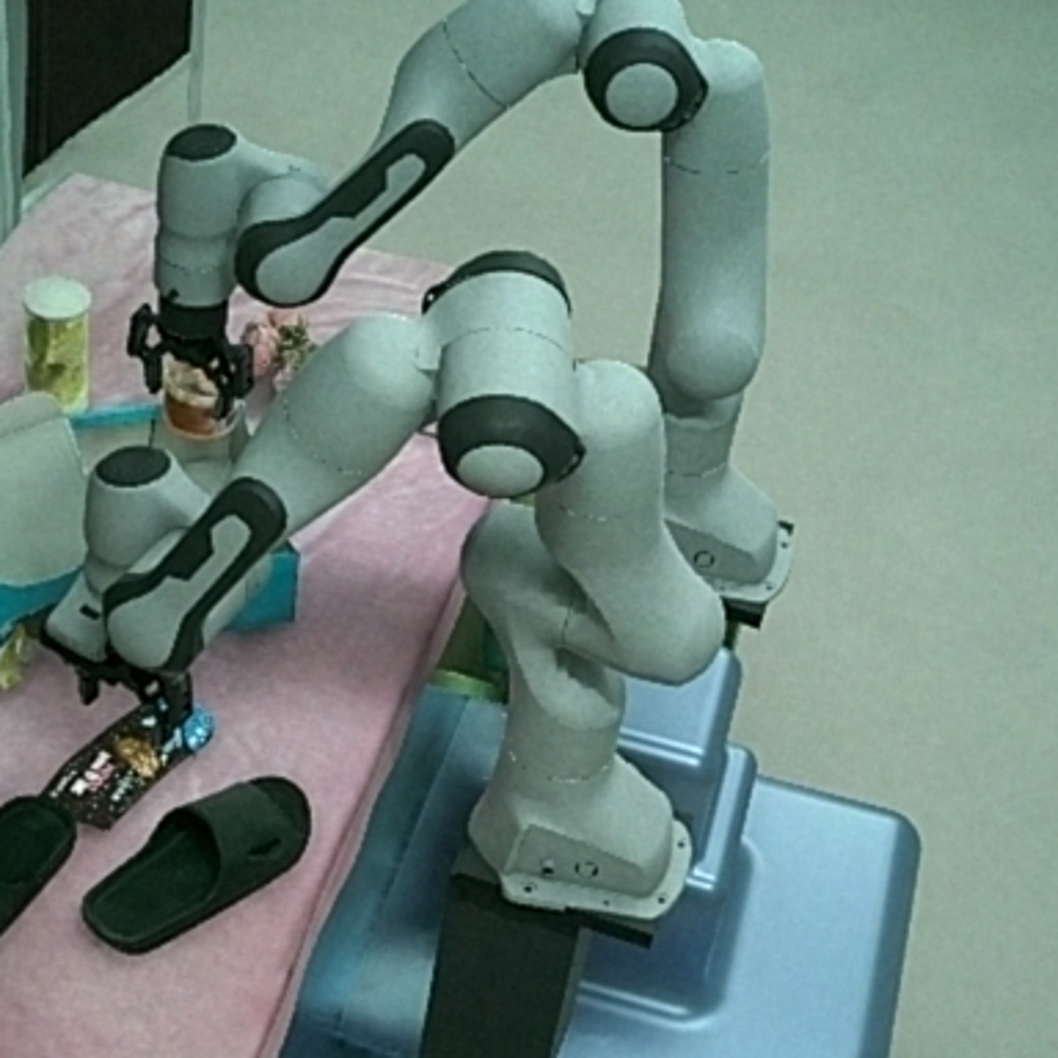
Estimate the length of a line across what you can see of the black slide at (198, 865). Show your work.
True span ≈ 11.2 cm
Opposite edges: (167, 813), (225, 910)
Span in pixels = sqrt((225 - 167)^2 + (910 - 813)^2) = 113 px
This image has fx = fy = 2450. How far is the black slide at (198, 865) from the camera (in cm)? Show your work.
Distance = focal length * true span / span in pixels = 2450 * 11.2 / 113 = 242.8 cm
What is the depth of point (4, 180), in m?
3.488
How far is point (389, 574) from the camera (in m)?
2.759
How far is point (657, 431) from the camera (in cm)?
201.6
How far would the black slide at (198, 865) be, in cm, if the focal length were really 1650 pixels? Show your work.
Distance = focal length * true span / span in pixels = 1650 * 11.2 / 113 = 163.5 cm
